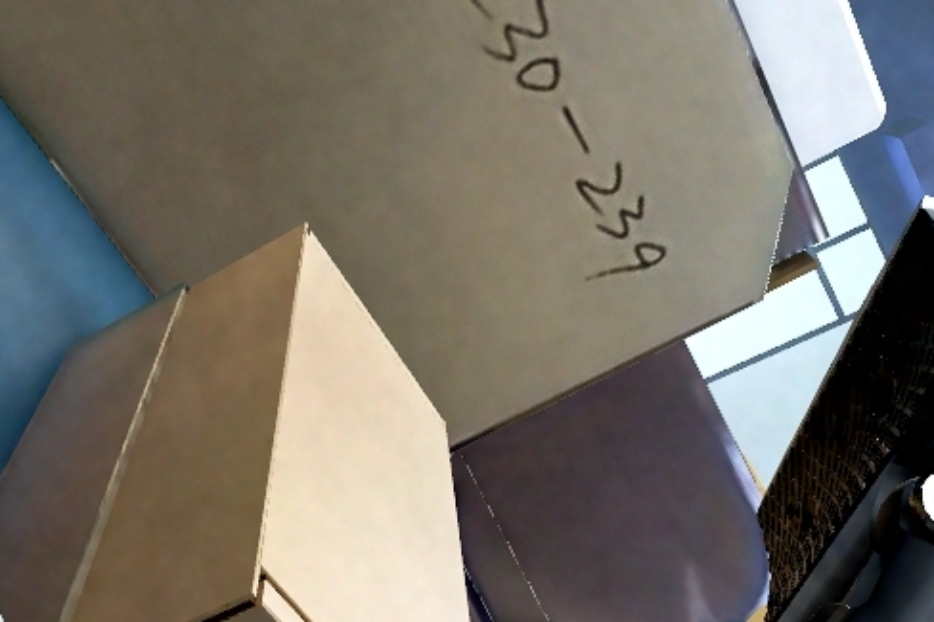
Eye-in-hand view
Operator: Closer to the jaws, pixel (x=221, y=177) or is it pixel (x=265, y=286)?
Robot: pixel (x=265, y=286)
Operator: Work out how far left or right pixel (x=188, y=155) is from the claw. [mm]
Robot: left 87 mm
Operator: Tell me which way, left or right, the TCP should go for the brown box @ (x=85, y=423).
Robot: left
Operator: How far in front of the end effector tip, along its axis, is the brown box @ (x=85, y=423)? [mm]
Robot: 76 mm
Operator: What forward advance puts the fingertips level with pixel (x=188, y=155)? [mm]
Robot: 248 mm
